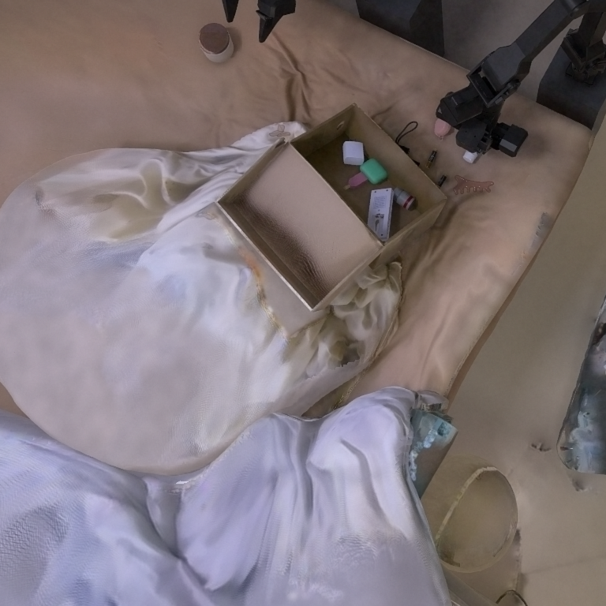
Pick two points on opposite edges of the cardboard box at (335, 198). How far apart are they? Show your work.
Physical size ≈ 37.3 cm
Endpoints: (265, 261), (397, 144)
Size in pixels = sqrt((397 - 265)^2 + (261 - 144)^2) = 176 px
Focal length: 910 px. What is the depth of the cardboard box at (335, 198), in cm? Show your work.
Depth = focal length * physical size / size in pixels = 910 * 37.3 / 176 = 192.9 cm
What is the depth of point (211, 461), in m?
1.756
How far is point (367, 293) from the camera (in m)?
1.831
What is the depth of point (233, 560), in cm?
165.1
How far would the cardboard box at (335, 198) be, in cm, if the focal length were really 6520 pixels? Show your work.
Depth = focal length * physical size / size in pixels = 6520 * 37.3 / 176 = 1381.8 cm
